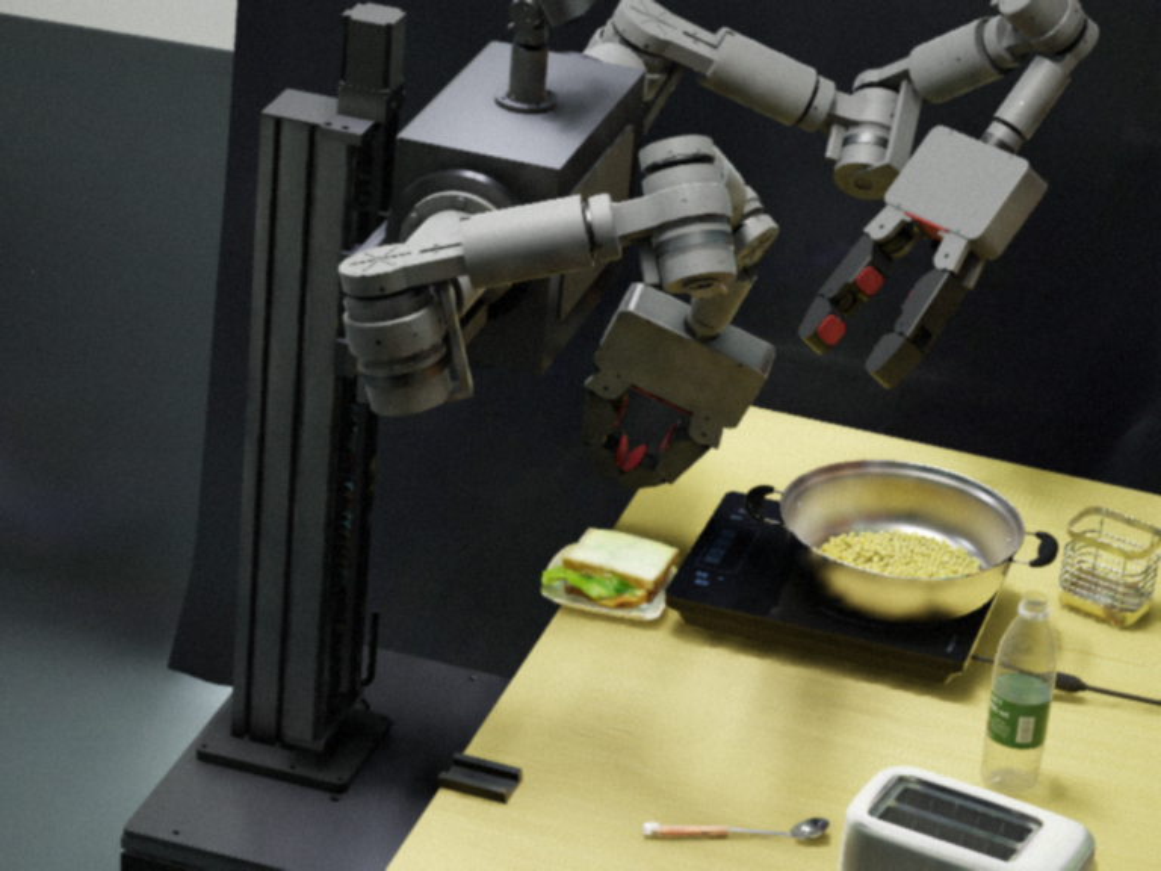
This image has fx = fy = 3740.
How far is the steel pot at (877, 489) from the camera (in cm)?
415.6
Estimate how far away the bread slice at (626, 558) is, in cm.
423.6
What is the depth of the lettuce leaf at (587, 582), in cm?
417.6
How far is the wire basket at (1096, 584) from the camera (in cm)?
436.3
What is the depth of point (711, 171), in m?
3.670
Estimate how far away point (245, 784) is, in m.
4.389
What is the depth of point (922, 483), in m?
4.270
